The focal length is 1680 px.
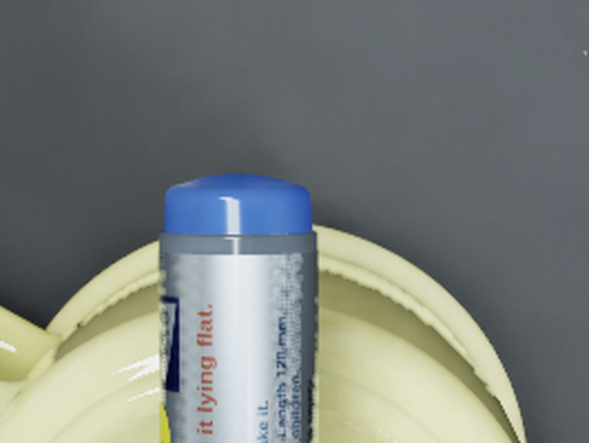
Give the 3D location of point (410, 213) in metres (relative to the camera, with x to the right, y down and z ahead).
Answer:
(0.021, -0.001, 0.303)

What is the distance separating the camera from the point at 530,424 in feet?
1.002

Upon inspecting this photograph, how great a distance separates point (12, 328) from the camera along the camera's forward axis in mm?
286

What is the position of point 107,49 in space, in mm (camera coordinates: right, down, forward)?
(-33, -30, 301)

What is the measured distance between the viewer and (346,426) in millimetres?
220

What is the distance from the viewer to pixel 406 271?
0.981 ft

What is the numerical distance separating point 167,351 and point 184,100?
12.4cm

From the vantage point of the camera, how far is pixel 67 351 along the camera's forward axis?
0.229 m

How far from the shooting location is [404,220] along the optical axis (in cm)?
30.3

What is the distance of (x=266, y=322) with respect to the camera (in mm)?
180

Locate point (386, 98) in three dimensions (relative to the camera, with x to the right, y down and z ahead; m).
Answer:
(0.016, -0.022, 0.302)

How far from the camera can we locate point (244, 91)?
30.2 centimetres

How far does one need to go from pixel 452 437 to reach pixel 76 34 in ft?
0.388

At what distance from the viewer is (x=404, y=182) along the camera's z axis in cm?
30.3
